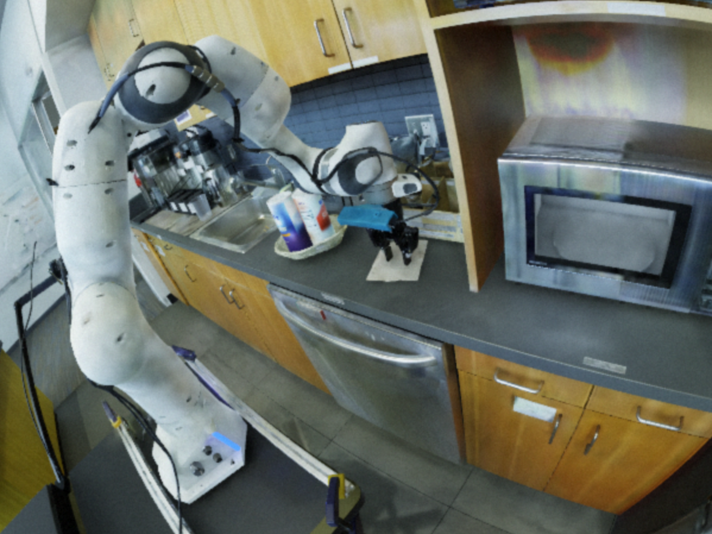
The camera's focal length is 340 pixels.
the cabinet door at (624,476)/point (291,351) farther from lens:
point (291,351)
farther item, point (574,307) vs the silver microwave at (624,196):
point (574,307)
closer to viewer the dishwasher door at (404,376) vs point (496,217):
point (496,217)
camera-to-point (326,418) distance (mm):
1506
